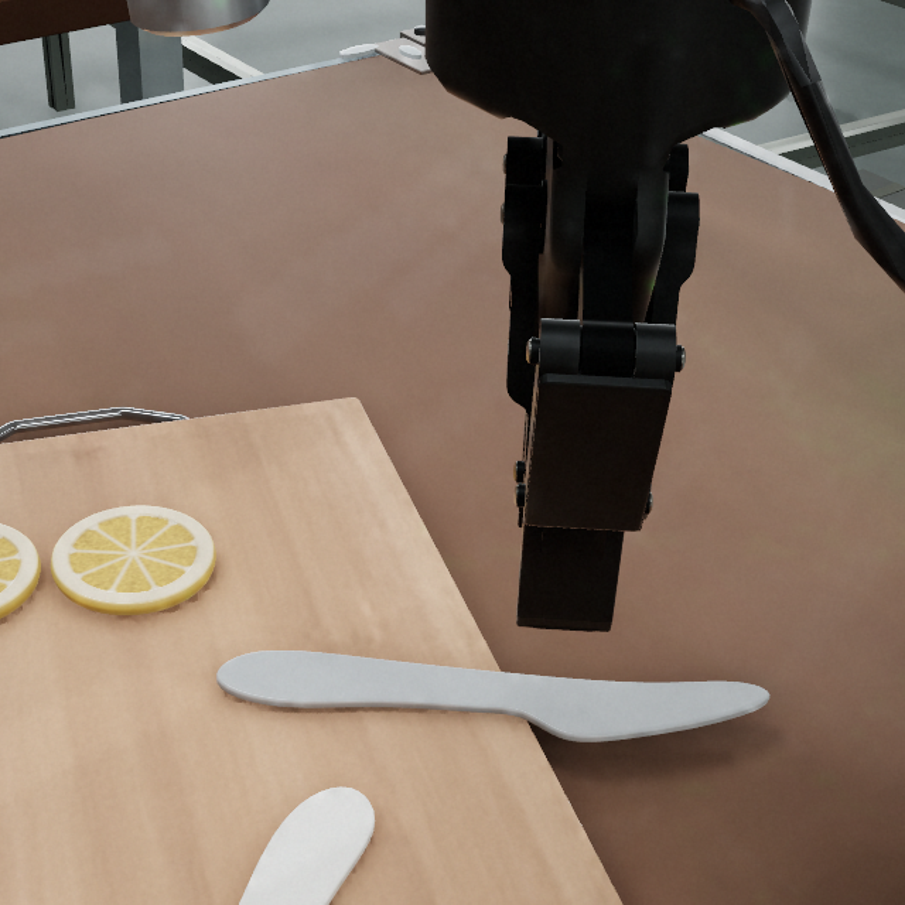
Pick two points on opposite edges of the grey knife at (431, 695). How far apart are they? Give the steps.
Physical span ≈ 17.0 cm
Edges: (216, 680), (735, 717)
Span in pixels = sqrt((735 - 216)^2 + (717 - 680)^2) = 520 px
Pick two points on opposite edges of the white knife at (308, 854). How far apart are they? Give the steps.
Physical span ≈ 2.6 cm
Edges: (275, 832), (346, 879)
Span in pixels = sqrt((346 - 275)^2 + (879 - 832)^2) = 85 px
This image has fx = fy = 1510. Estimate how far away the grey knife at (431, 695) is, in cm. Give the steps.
Distance = focal length * physical span / span in pixels = 1510 * 17.0 / 520 = 49.4 cm
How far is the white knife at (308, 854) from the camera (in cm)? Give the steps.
Distance = focal length * physical span / span in pixels = 1510 * 2.6 / 85 = 46.2 cm
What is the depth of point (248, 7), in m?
0.26
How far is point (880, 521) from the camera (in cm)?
61.5
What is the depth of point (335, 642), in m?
0.52
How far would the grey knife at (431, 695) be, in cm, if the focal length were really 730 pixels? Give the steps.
Distance = focal length * physical span / span in pixels = 730 * 17.0 / 520 = 23.9 cm
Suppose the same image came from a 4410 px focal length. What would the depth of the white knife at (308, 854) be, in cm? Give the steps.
Distance = focal length * physical span / span in pixels = 4410 * 2.6 / 85 = 134.9 cm
